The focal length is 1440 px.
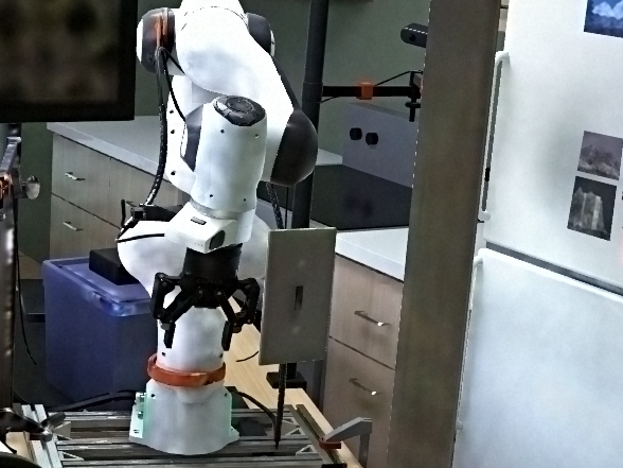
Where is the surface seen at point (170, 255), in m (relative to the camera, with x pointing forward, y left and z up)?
(2.273, 0.223, -0.033)

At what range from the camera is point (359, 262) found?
3275 mm

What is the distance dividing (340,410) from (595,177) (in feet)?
3.971

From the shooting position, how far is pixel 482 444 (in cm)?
257.2

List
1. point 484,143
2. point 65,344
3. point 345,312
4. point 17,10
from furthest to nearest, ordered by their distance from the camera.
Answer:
point 345,312 > point 65,344 > point 484,143 > point 17,10

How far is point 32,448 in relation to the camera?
235.9 centimetres

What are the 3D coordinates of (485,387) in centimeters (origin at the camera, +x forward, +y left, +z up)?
(255.8, -30.9, -27.2)

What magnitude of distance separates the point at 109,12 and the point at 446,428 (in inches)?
18.79

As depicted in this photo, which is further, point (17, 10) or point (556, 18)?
point (556, 18)

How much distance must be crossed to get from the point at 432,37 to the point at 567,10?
3.717 ft

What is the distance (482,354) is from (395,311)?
0.601 metres

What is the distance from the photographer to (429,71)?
1.286m

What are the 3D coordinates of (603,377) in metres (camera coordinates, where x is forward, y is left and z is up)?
(2.318, -0.468, -0.229)

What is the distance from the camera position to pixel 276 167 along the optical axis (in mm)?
1923

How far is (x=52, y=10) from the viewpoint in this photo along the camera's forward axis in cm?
109.2

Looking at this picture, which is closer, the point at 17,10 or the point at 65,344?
the point at 17,10

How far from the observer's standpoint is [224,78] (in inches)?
81.93

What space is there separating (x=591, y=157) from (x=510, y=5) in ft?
1.047

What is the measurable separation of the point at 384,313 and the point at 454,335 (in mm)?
1909

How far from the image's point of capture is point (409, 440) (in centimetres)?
134.2

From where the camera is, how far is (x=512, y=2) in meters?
2.460

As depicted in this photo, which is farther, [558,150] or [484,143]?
[558,150]

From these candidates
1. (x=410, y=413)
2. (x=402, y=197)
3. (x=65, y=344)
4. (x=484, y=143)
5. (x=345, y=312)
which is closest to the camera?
(x=484, y=143)
